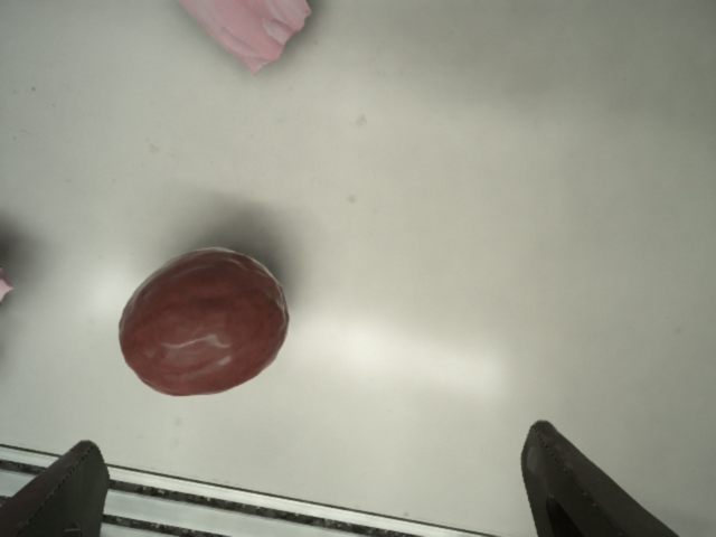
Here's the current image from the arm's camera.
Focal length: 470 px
Out of pixel (163, 350) and pixel (478, 340), the one further from the camera is pixel (478, 340).
Out of pixel (433, 374) and the dark reddish-brown fruit at (182, 310), the one further from the camera is pixel (433, 374).
Out of pixel (16, 206) and pixel (699, 502), the one further from the camera is pixel (699, 502).
Pixel (610, 2) appears at a camera distance of 23.3 cm.
The segment joining the dark reddish-brown fruit at (182, 310) and pixel (699, 502) has a length of 35.7 cm.
The camera sees pixel (503, 308) at a depth of 27.8 cm.
Pixel (478, 340) and pixel (163, 350) sit about 17.7 cm from each other.
